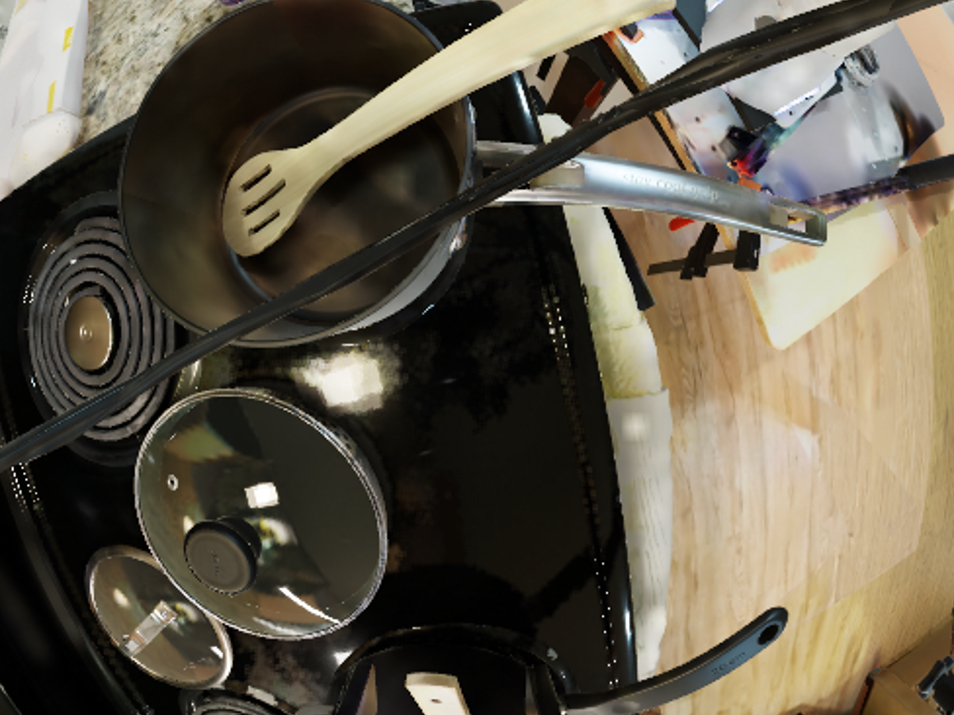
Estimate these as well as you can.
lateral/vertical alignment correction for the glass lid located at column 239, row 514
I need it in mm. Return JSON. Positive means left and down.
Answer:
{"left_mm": 142, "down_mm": -29}
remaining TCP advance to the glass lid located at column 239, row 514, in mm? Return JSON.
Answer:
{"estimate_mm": 135}
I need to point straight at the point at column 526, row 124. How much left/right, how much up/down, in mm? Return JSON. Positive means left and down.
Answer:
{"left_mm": -50, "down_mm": -295}
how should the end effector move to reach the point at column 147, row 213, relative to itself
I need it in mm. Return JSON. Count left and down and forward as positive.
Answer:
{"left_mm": 161, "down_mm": -199, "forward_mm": 40}
